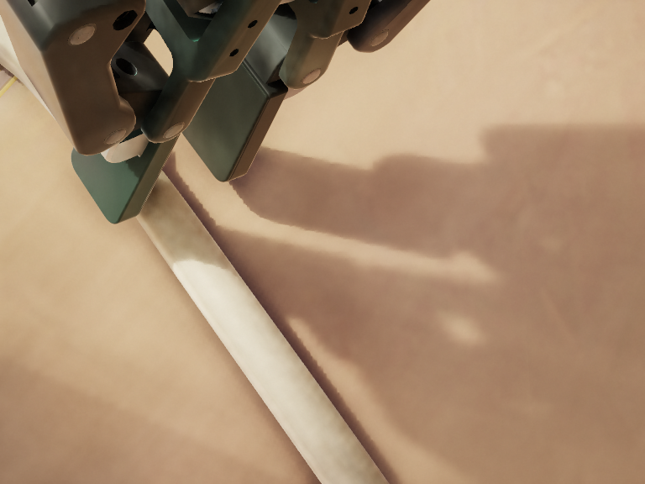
The photo places the spot at [165, 90] at a depth of 452 millimeters.
distance from the wooden spoon at [279, 370] to the spot at [369, 481] is roughly 34 millimeters
The straight-line distance between the spot at [30, 58] and the spot at [3, 56] is 98 millimeters.
Seen from the camera, the spot at [141, 170] lies at a depth of 481 millimeters.
The wooden spoon at [279, 370] appears at a camera distance of 491 millimeters.
Measured point to point, the spot at [284, 7] and the spot at [141, 170] are 50 millimeters apart.
Measured from the camera, the spot at [284, 7] is 486 millimeters away.
The distance from the camera to the spot at [3, 56] is 521 millimeters.
